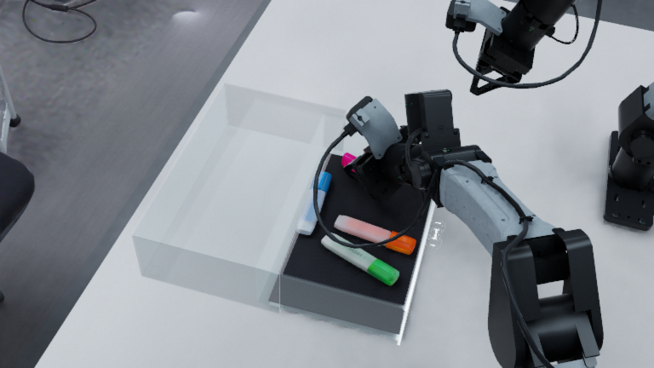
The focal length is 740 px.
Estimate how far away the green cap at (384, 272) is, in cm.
97.9
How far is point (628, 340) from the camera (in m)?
0.975
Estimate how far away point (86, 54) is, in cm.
253.6
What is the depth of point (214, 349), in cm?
94.0
